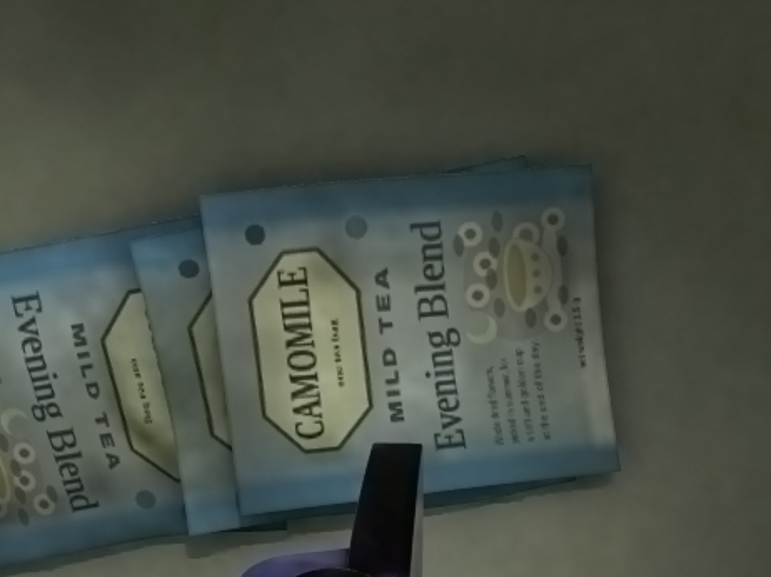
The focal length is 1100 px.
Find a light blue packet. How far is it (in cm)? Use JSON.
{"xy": [508, 394], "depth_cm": 22.0}
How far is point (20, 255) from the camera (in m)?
0.224
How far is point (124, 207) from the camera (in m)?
0.222
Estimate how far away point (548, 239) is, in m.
0.214
